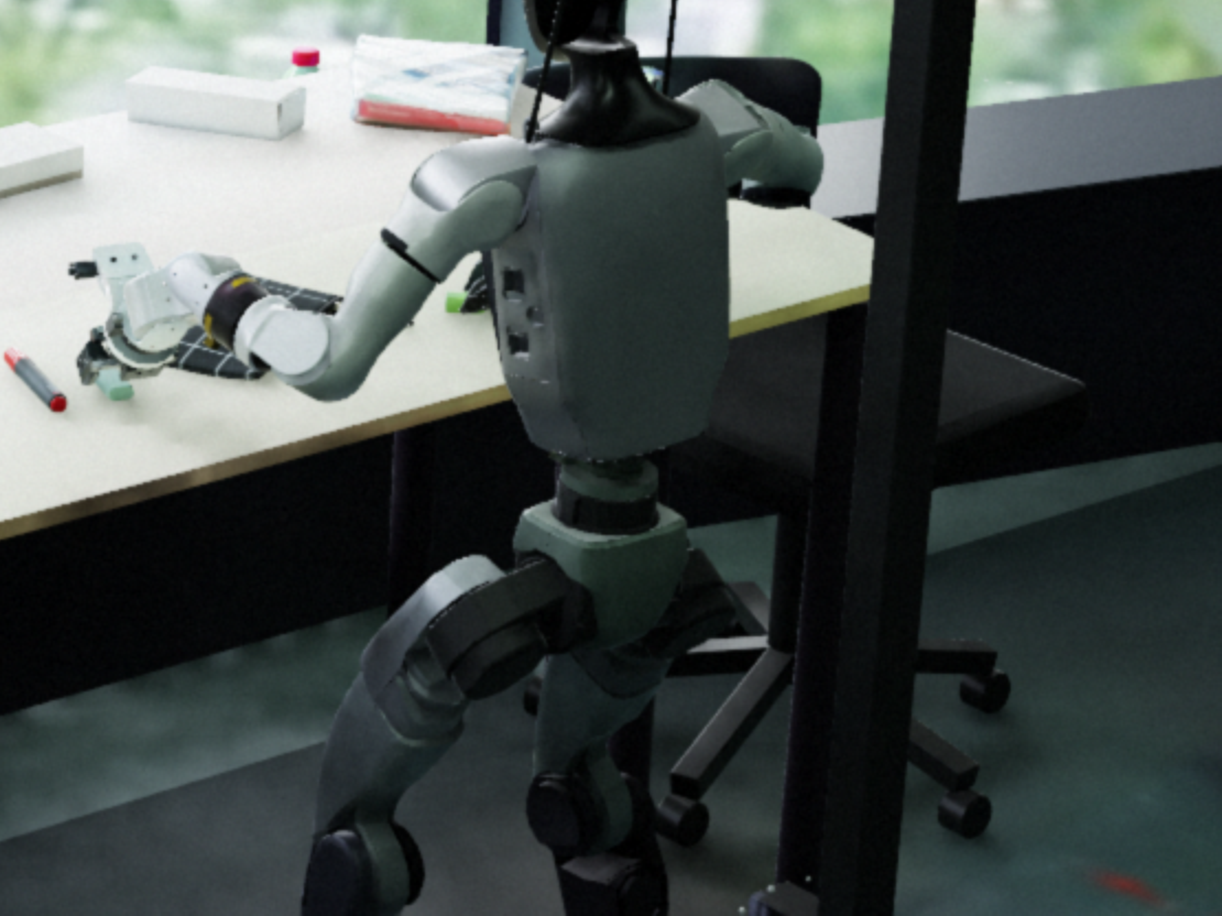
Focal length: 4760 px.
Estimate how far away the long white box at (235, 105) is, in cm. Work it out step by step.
Physical size: about 18.8 cm
Opposite edges: (125, 91), (305, 115)
Size in pixels = sqrt((305 - 125)^2 + (115 - 91)^2) = 182 px
Distance from the camera = focal length * physical size / size in pixels = 4760 * 18.8 / 182 = 491.7 cm
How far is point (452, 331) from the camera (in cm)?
445.1
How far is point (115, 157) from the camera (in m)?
4.84
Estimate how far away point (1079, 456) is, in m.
6.23
